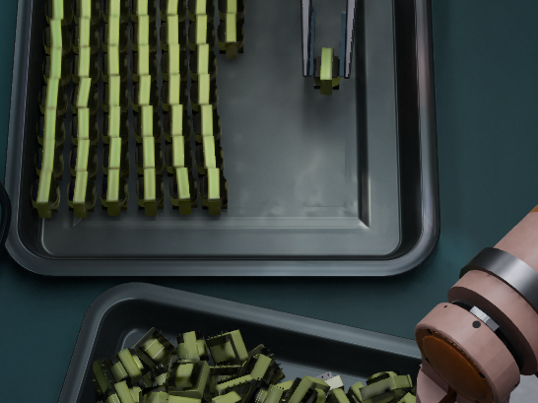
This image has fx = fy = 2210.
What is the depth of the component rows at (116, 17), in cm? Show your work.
Real size: about 12.0 cm
Edge pixels: (45, 13), (213, 23)
Size in pixels = sqrt((213 - 45)^2 + (23 - 13)^2) = 168 px
Distance from the camera = focal length * real size / size in pixels = 2210 * 12.0 / 168 = 157.9 cm
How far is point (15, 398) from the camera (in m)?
1.446
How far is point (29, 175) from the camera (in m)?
1.513
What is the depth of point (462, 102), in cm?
152.9
